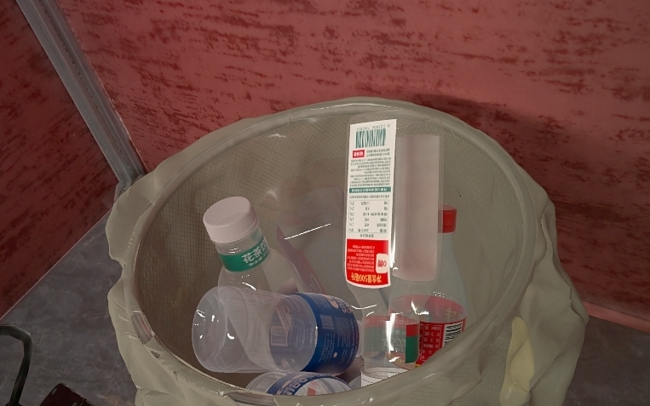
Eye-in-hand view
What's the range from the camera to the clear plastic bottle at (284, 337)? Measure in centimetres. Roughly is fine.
~44 cm
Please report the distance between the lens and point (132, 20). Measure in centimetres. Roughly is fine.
~74 cm
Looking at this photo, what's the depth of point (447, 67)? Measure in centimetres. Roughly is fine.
~55 cm
